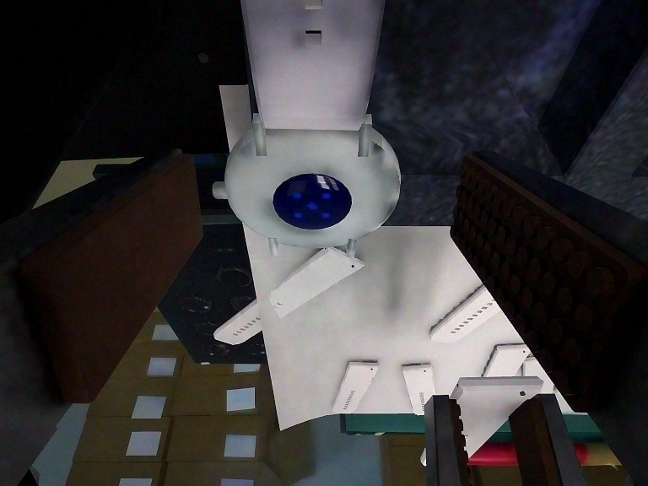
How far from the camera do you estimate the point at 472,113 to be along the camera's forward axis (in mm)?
120

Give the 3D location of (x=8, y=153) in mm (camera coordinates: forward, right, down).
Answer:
(236, -186, -53)

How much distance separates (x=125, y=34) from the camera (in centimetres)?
38.3

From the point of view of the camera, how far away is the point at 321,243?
4.63 inches

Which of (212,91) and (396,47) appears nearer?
(396,47)

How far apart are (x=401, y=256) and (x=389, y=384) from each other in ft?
0.578

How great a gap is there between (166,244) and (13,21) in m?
0.284

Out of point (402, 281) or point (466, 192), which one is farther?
point (402, 281)

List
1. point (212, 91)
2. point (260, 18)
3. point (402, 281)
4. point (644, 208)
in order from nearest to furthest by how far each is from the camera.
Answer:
point (260, 18)
point (644, 208)
point (402, 281)
point (212, 91)

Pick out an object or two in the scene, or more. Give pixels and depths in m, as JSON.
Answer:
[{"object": "loose white strap", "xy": [326, 266], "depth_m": 0.191}, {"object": "white smartwatch", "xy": [292, 143], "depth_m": 0.090}]

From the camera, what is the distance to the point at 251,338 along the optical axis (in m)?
0.685

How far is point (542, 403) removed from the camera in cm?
11.5

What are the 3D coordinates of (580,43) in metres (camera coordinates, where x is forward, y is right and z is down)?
(0.104, 0.064, -0.050)

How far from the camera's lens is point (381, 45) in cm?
10.4

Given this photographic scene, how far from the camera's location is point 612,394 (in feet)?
0.155

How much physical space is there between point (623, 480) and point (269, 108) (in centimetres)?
190.7

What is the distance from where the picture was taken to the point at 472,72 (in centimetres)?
11.0

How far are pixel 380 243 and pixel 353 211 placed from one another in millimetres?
81
